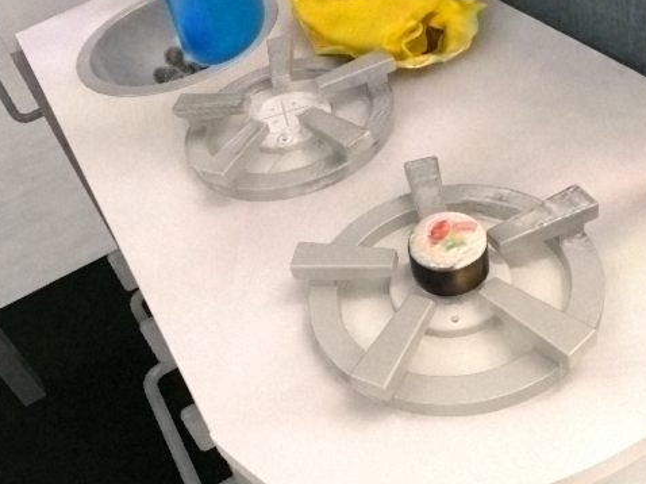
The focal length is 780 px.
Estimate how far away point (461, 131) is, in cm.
43.6
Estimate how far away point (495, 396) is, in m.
0.30
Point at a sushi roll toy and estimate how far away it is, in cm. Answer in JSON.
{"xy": [457, 239], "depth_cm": 32.7}
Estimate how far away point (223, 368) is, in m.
0.36
